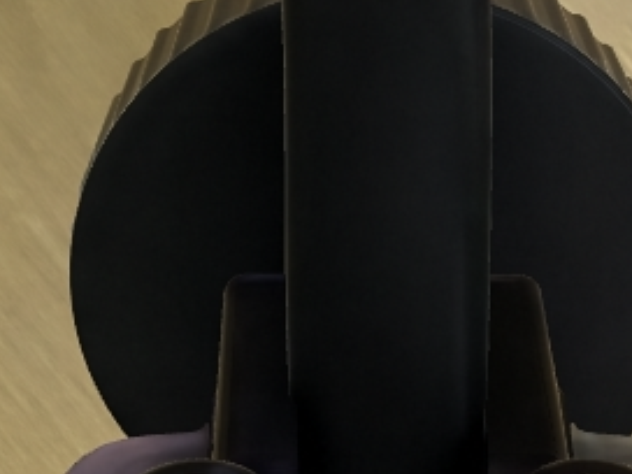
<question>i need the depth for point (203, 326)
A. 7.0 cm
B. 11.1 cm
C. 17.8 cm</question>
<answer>C</answer>
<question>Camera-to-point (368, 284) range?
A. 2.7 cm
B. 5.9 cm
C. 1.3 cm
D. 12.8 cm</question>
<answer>D</answer>
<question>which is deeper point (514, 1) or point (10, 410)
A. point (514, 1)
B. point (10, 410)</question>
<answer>B</answer>
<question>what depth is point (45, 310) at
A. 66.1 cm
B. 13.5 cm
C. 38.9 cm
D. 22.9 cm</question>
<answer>C</answer>
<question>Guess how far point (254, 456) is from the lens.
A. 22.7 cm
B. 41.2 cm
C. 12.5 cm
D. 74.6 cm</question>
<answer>C</answer>
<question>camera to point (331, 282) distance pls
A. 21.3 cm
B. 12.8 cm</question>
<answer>B</answer>
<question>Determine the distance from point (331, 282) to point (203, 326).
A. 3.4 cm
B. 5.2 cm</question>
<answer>B</answer>
